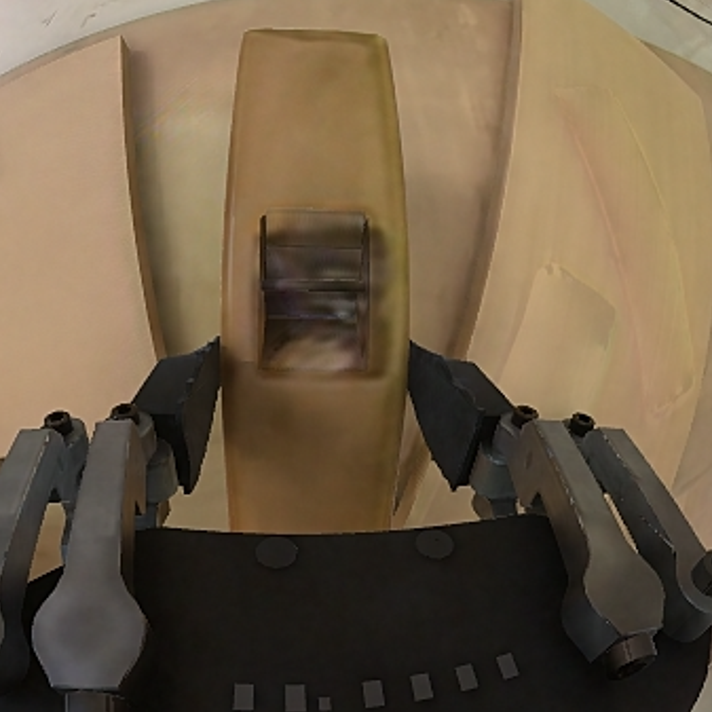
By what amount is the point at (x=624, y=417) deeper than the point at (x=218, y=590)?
197 mm.
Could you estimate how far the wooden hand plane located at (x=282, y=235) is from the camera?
109 mm.
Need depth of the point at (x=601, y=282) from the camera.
222 mm.
